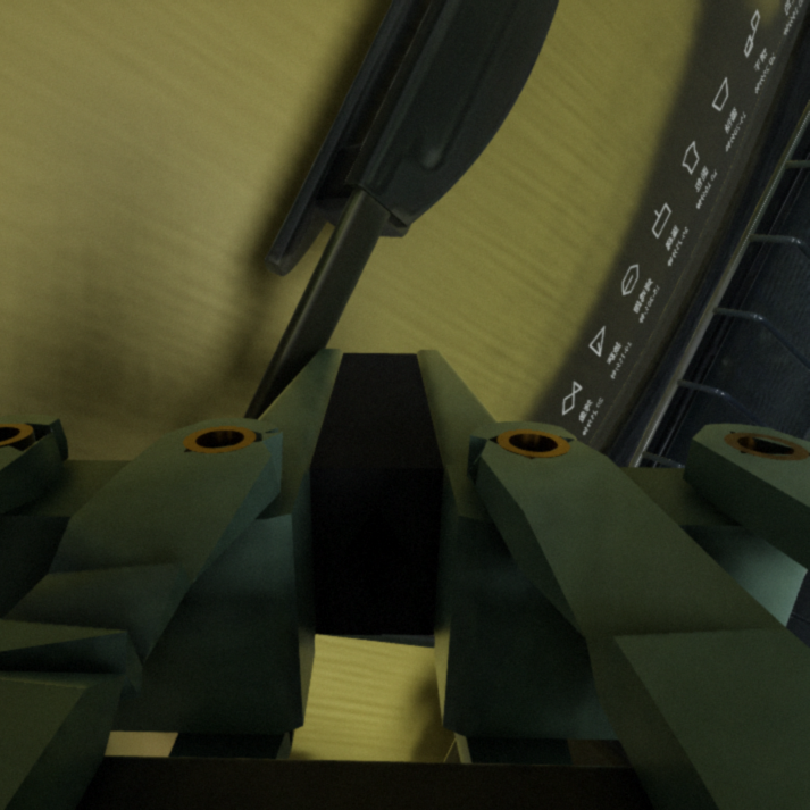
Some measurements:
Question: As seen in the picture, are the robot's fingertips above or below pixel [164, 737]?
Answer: In the picture, the robot's fingertips are above pixel [164, 737].

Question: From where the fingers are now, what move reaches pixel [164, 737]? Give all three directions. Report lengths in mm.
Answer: To get to pixel [164, 737]: 61 mm to the left, 105 mm down and 14 mm forward.

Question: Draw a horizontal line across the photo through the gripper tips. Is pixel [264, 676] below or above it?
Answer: In the photo, pixel [264, 676] is below the gripper tips.

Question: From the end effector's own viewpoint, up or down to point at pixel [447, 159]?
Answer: Head up to aim at pixel [447, 159].

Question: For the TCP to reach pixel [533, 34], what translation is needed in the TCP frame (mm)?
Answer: 31 mm to the right, 68 mm up and 36 mm forward, gripper frame.

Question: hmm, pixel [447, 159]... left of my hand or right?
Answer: Confirmed: right.

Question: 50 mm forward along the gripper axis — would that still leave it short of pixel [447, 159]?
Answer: no

